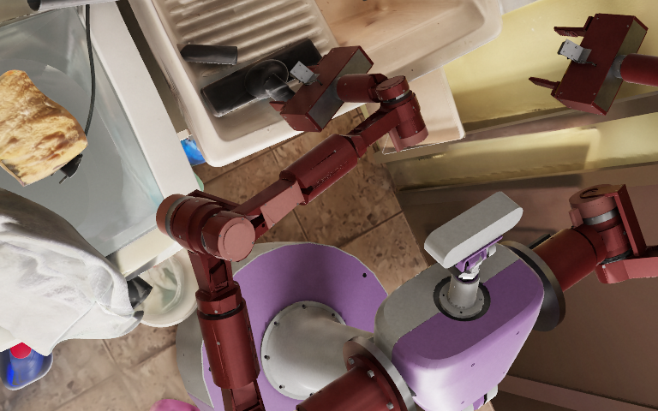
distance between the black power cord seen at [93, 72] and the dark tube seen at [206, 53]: 0.24 m
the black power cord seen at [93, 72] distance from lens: 1.36 m
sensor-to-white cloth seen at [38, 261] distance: 1.31 m
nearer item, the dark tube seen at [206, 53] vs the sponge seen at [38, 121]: the sponge
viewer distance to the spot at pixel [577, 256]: 1.47 m
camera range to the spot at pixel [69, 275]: 1.36 m
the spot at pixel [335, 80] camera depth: 1.39 m
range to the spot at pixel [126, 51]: 1.39 m
